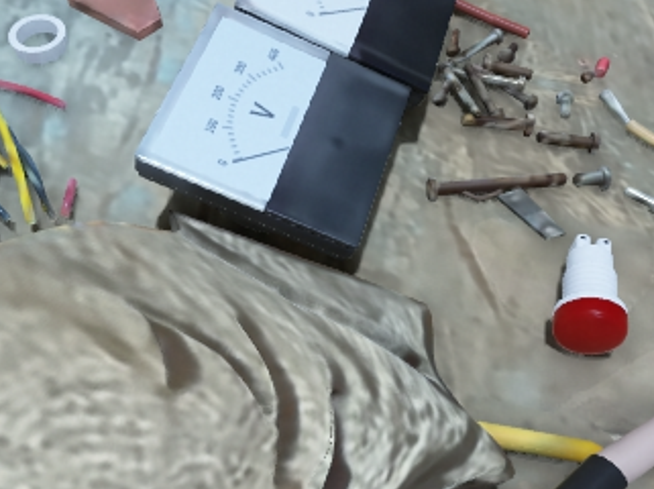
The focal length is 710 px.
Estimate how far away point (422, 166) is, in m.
0.329
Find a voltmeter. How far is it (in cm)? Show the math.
Pixel: (300, 174)
Edges: (170, 87), (380, 180)
Span in the image = √((380 - 170)² + (180 - 87)²) = 230 px
Real span ≈ 8.9 cm
Depth = focal length × real span / span in the image = 710 × 8.9 / 230 = 27.5 cm
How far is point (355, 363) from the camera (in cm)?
22.5
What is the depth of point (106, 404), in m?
0.198
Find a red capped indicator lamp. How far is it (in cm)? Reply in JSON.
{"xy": [597, 324], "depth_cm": 26.2}
